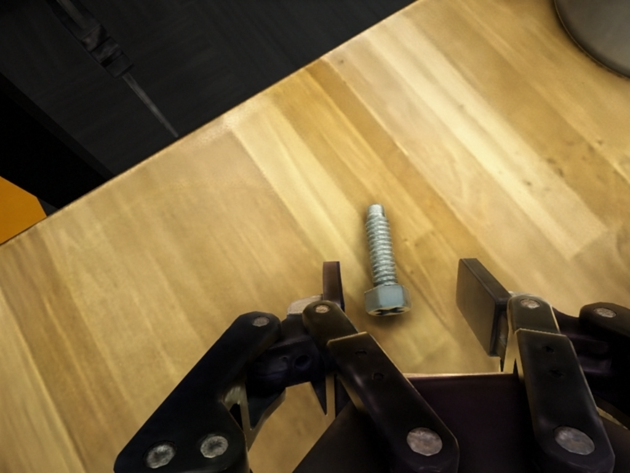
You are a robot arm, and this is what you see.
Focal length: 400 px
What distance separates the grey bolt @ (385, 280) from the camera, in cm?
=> 17.6 cm
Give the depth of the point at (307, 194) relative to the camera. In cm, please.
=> 20.2 cm
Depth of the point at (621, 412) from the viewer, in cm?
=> 10.9 cm
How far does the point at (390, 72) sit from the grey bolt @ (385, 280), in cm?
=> 11.9 cm
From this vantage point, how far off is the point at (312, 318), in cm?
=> 11.8 cm
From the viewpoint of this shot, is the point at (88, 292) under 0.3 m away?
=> Yes
